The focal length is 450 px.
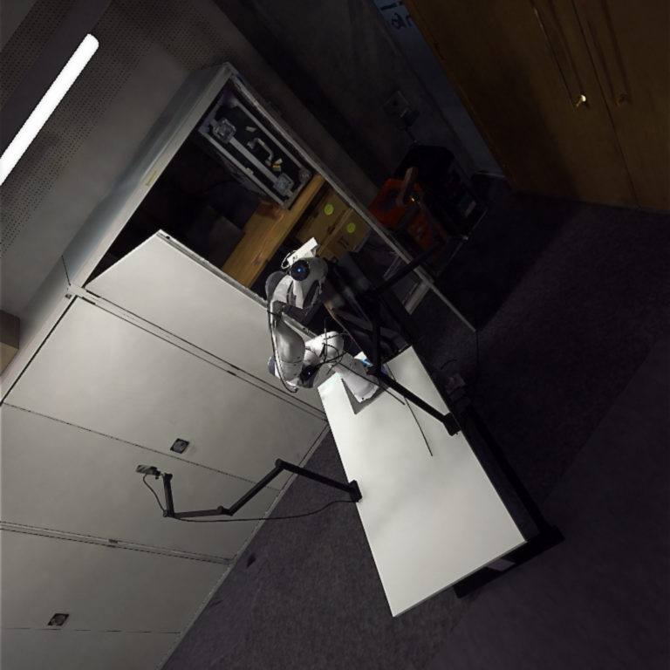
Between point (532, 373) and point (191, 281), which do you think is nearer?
point (191, 281)

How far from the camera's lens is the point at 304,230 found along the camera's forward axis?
2806 millimetres

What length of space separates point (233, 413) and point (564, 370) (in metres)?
1.983

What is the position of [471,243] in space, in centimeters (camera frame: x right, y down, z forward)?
(100.9, -67.4, 336.1)

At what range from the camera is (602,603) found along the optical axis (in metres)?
1.953

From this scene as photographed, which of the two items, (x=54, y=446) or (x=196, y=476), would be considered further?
(x=196, y=476)

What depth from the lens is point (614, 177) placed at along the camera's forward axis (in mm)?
2567

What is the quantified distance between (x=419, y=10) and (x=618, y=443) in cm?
240.6

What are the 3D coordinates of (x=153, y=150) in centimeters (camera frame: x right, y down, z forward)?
(-92.7, -94.5, 232.7)

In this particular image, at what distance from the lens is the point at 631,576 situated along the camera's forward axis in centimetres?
193.2

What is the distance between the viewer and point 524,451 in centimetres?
244.5

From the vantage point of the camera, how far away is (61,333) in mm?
2211

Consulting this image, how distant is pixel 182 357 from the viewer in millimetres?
2589

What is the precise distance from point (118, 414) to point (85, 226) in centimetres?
107.8

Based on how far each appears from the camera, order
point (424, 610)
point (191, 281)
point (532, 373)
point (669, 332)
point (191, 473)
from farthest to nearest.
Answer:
point (191, 473) > point (532, 373) > point (424, 610) > point (669, 332) > point (191, 281)

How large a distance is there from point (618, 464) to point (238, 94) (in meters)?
2.686

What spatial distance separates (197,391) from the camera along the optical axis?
272.0 cm
